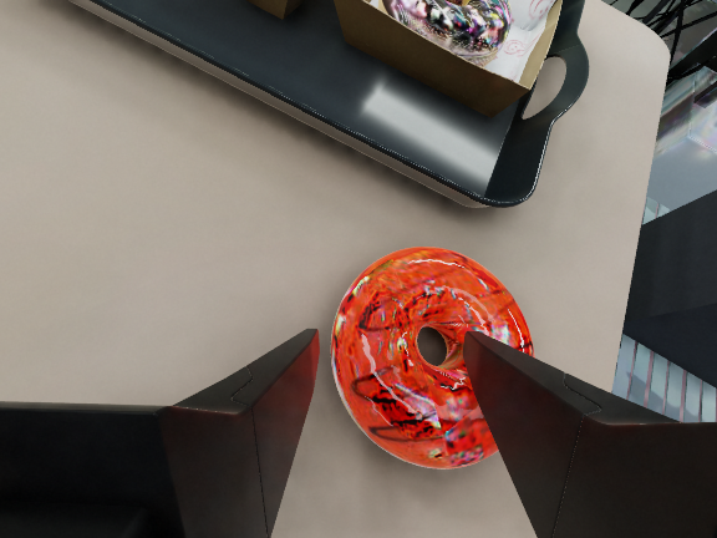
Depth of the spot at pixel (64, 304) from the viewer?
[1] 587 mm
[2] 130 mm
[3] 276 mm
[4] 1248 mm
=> [2]
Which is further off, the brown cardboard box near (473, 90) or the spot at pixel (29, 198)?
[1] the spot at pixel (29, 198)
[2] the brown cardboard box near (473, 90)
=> [2]
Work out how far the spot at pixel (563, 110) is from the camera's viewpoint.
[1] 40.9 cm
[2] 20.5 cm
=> [2]
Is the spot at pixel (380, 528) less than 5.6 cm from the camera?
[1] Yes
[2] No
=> [2]
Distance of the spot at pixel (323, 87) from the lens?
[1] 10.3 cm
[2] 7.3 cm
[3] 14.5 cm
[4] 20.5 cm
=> [4]
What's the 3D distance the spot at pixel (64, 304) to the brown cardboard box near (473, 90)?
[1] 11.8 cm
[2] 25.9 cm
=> [2]
